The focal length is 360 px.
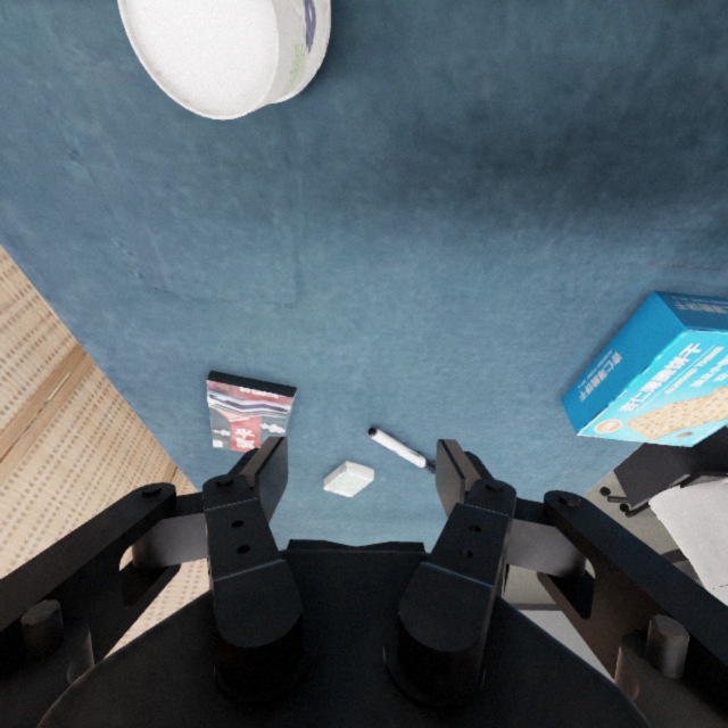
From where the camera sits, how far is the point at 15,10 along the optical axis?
0.629 feet

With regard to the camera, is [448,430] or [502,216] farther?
[448,430]

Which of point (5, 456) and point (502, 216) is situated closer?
point (502, 216)

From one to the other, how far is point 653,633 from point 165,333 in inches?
15.73

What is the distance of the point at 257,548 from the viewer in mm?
70

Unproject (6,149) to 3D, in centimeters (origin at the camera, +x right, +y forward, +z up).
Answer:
(-24.1, 24.1, 14.4)

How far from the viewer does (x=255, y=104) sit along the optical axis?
136 mm

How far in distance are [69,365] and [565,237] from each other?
91.1cm

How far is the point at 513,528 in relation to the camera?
0.10 metres

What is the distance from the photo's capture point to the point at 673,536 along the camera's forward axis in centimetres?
61.4

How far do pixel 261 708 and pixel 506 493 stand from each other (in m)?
0.08

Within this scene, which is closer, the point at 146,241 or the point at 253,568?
the point at 253,568

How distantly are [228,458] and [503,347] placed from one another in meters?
0.43

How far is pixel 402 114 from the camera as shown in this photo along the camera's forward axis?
0.734 ft

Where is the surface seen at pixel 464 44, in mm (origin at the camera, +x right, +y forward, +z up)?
(56, 200, 178)

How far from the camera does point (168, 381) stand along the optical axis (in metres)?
0.42

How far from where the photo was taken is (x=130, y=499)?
0.10 m
